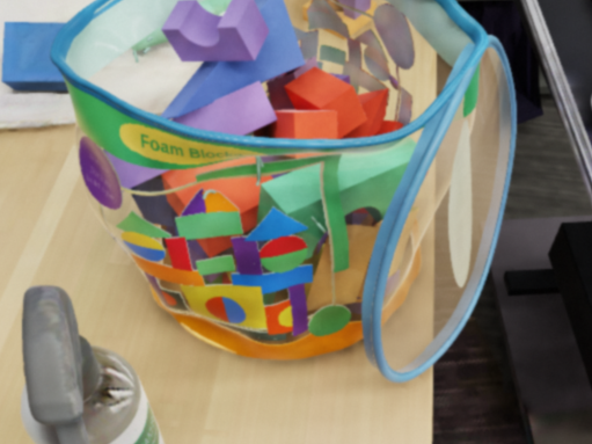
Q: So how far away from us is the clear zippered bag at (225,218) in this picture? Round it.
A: about 54 cm
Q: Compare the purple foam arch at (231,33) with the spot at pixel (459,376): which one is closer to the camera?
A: the purple foam arch at (231,33)
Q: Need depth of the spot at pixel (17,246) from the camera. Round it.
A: about 74 cm
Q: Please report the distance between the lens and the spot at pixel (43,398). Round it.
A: about 36 cm
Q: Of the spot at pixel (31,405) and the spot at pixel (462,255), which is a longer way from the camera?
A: the spot at pixel (462,255)
